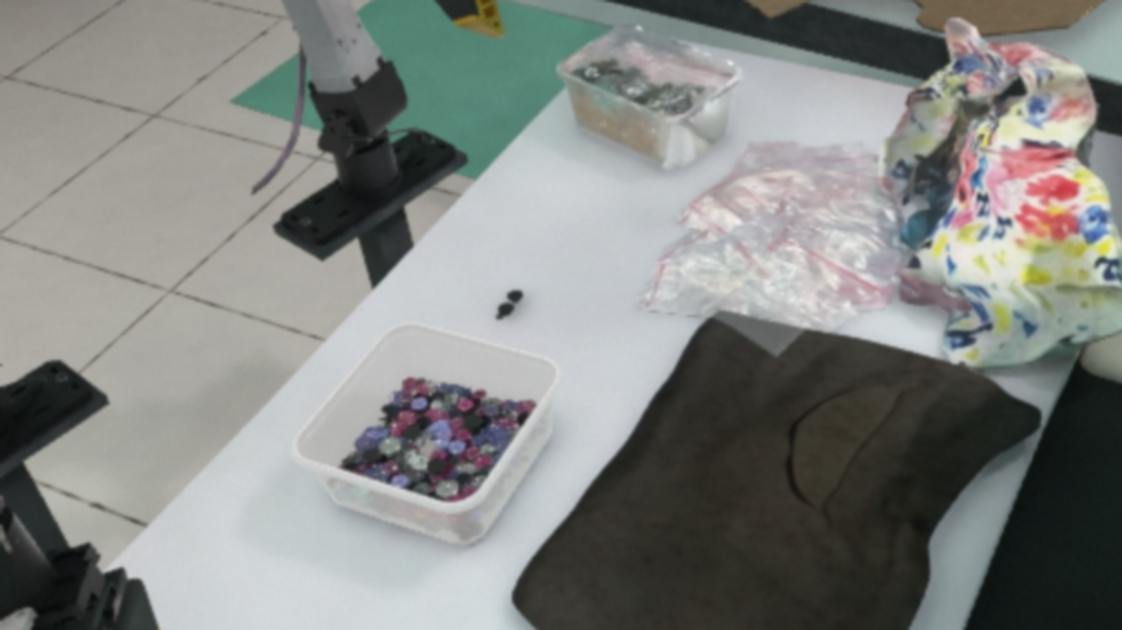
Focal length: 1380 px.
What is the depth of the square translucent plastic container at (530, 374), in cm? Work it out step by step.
Real size ≈ 18.3 cm
Edge pixels: (331, 393), (534, 460)
Size in pixels = sqrt((534 - 331)^2 + (460 - 393)^2) = 214 px
Depth = focal length * real size / size in pixels = 1380 * 18.3 / 214 = 118.0 cm
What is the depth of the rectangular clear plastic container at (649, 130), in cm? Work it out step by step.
Real size ≈ 20.5 cm
Edge pixels: (561, 60), (728, 127)
Size in pixels = sqrt((728 - 561)^2 + (127 - 60)^2) = 180 px
Depth = focal length * real size / size in pixels = 1380 * 20.5 / 180 = 157.2 cm
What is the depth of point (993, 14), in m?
1.501
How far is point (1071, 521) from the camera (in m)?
1.147
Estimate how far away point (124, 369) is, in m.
1.788
